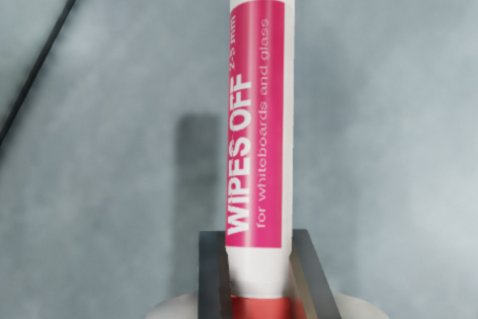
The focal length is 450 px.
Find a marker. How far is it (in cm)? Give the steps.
Position in the image: (262, 65)
Edge pixels: (228, 142), (292, 142)
Size in pixels = 292 - 228 = 64 px
True size ≈ 1.6 cm
Depth = focal length * true size / size in pixels = 450 * 1.6 / 64 = 11.2 cm
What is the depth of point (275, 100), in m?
0.110
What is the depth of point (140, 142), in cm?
18.3
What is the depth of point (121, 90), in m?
0.184
